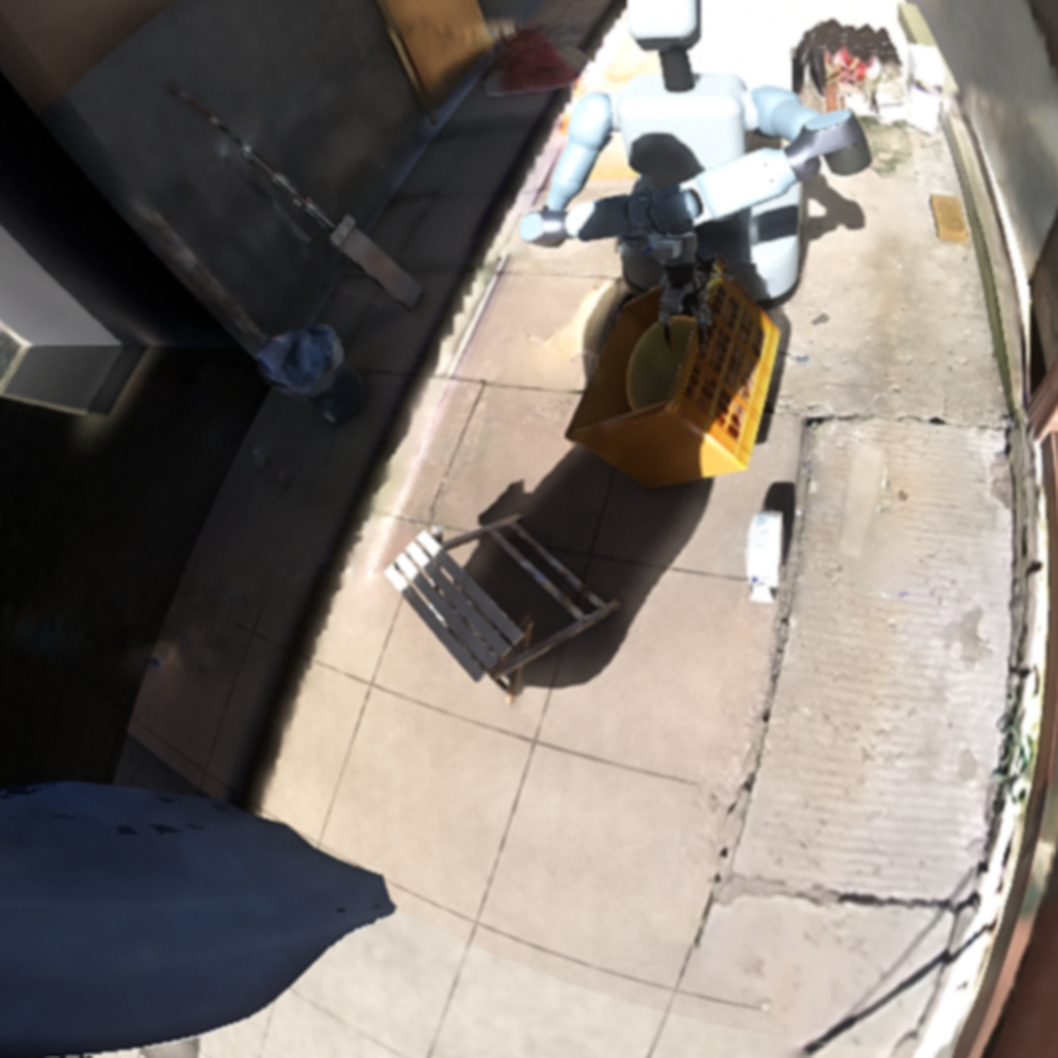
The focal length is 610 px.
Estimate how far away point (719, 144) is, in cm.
123.4
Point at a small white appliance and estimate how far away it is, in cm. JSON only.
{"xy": [761, 528], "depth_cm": 123.6}
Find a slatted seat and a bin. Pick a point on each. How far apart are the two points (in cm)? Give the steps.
Slatted seat: at (446, 611), depth ≈ 127.5 cm
Bin: at (290, 354), depth ≈ 196.9 cm
Gap across the image ≈ 97.7 cm
Depth gap = 196.9 − 127.5 = 69.4 cm
Straight-line distance = √(gap across the image² + depth gap²) = √(97.7² + 69.4²) = 119.8 cm
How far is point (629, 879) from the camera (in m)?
1.122
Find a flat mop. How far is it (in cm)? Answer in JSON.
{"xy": [368, 256], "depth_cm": 207.6}
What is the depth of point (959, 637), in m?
1.147
